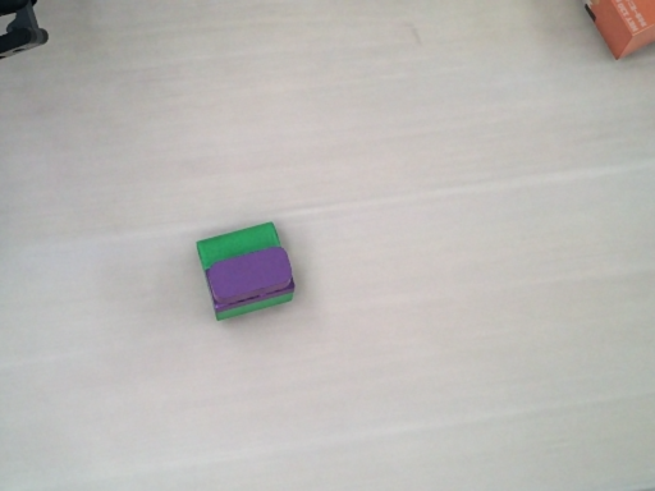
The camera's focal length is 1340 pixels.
The purple toy block @ (x=237, y=289) lies at roughly 39.0 in from the camera.
A ruler laid along the purple toy block @ (x=237, y=289) would read about 2.5 in.
